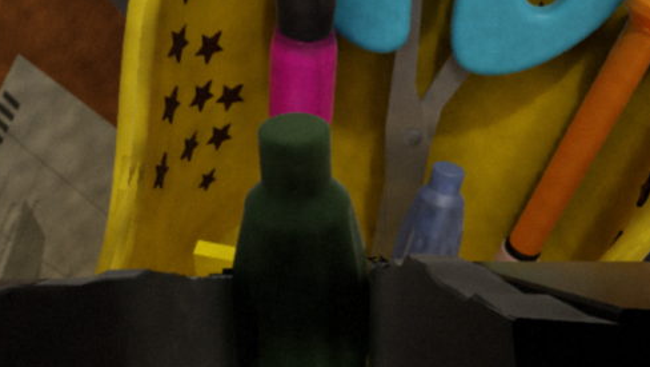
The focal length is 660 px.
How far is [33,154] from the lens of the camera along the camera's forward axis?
0.163m

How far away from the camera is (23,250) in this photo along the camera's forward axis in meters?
0.164

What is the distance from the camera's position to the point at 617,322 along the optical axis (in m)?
0.016

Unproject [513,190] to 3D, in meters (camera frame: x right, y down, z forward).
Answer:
(0.050, 0.002, 0.176)

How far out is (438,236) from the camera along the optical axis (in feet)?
0.468

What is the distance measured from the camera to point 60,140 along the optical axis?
17.2 cm

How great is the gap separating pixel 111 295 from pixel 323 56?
109 millimetres

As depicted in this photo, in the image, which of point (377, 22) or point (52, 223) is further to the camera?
point (52, 223)

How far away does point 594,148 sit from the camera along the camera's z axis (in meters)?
0.147

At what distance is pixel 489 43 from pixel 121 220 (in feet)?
0.286

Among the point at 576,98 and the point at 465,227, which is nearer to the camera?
the point at 576,98

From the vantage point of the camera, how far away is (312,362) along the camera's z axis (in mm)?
67

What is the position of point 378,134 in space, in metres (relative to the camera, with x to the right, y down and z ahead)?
(0.015, -0.014, 0.182)

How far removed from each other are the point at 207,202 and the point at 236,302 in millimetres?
130

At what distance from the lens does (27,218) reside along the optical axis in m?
0.164

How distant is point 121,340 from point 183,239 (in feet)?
0.518

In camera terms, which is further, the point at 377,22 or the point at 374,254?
the point at 374,254
